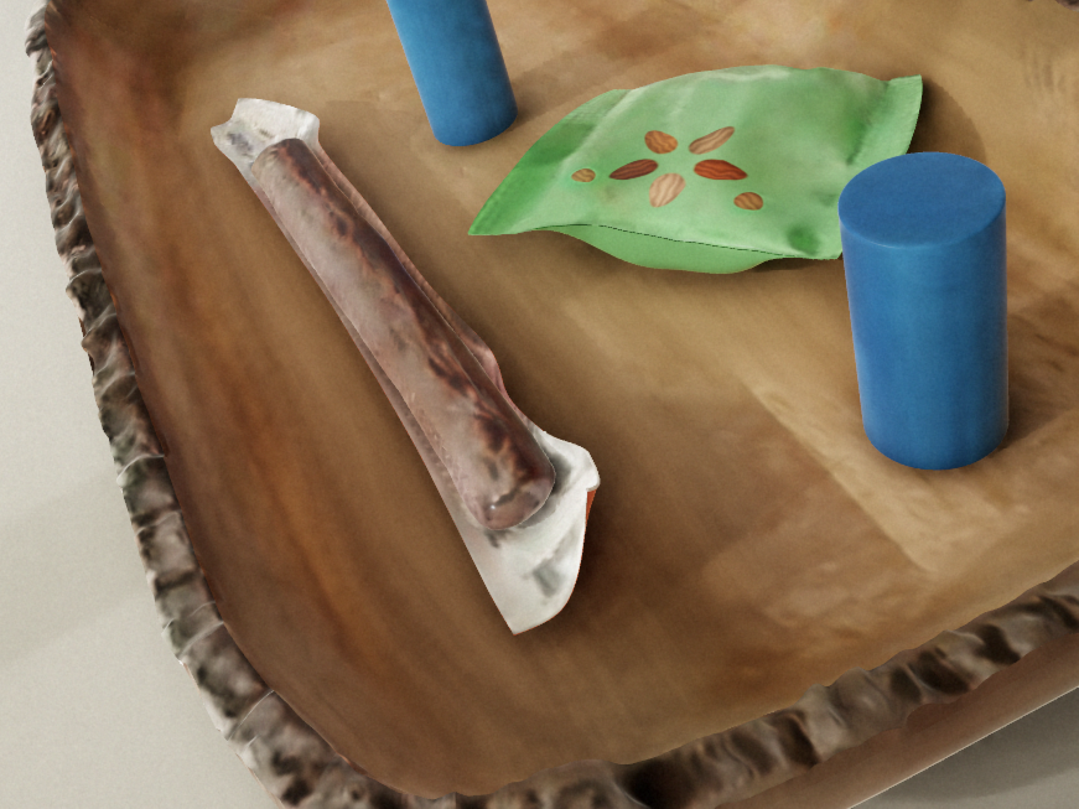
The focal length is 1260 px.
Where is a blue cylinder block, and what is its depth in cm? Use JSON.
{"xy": [475, 92], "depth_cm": 39.3}
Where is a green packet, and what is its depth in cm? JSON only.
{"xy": [646, 149], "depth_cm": 33.5}
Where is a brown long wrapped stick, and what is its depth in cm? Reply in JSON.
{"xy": [513, 545], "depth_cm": 26.5}
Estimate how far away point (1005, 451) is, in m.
0.26
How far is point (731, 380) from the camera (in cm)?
29.5
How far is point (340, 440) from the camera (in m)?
0.32
